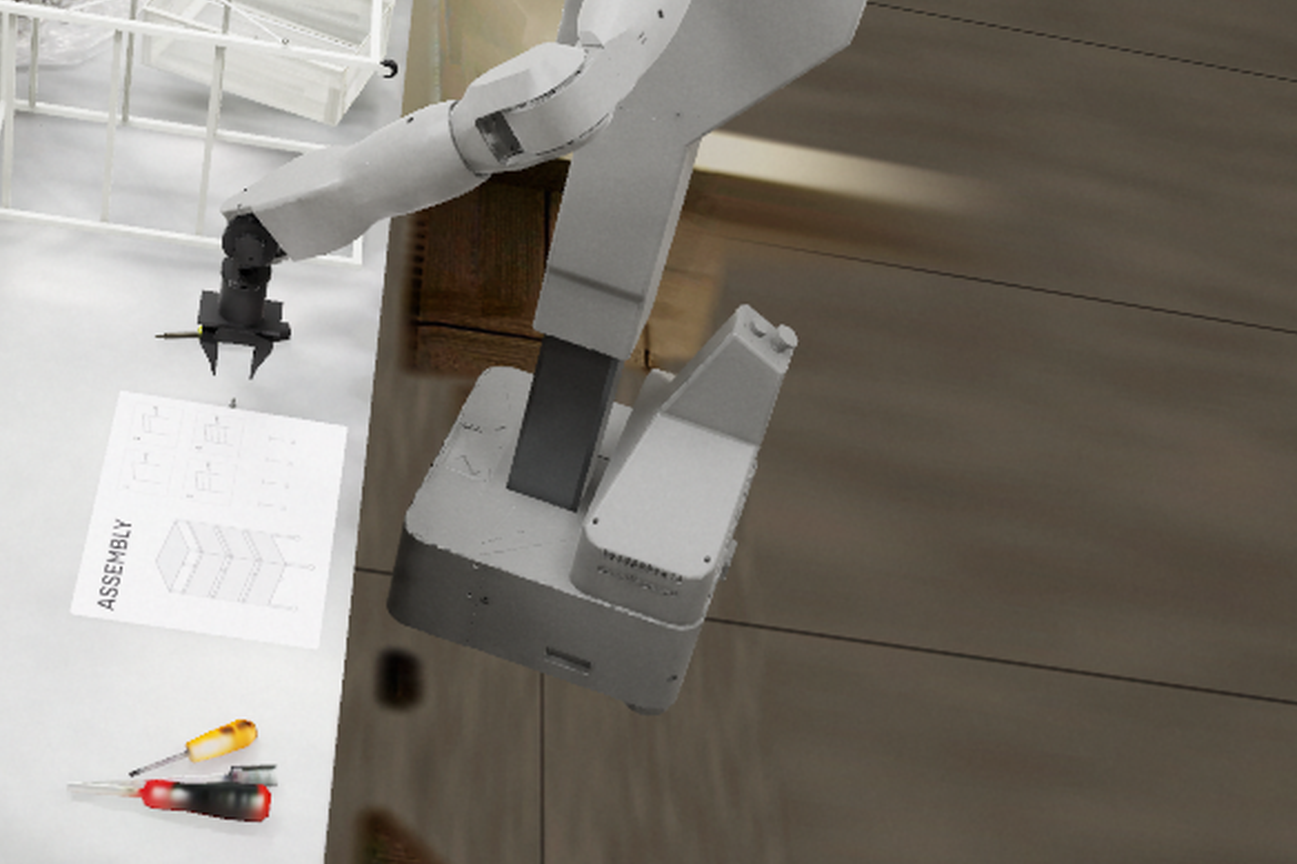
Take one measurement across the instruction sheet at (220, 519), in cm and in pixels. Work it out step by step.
Actual span ~ 28.6 cm
Opposite edges: (95, 502), (332, 536)
Apparent span = sqrt((332 - 95)**2 + (536 - 502)**2) = 239 px
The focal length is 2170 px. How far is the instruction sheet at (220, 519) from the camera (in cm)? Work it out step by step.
Depth = focal length * actual span / apparent span = 2170 * 28.6 / 239 = 259.7 cm
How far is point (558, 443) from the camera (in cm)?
344.1
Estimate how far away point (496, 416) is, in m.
3.657
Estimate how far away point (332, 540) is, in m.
2.635
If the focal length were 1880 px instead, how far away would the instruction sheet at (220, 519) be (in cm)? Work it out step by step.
Depth = focal length * actual span / apparent span = 1880 * 28.6 / 239 = 225.0 cm
